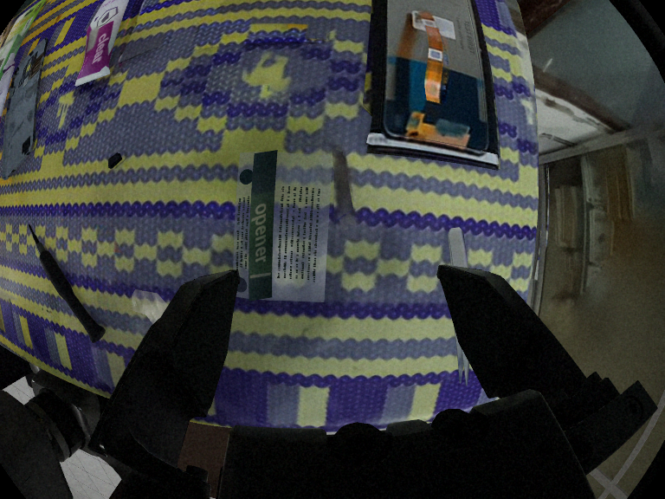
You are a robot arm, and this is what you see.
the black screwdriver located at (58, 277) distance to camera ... 13.4 cm
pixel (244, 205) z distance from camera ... 14.9 cm
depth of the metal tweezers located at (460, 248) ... 15.9 cm
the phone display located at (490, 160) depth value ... 15.1 cm
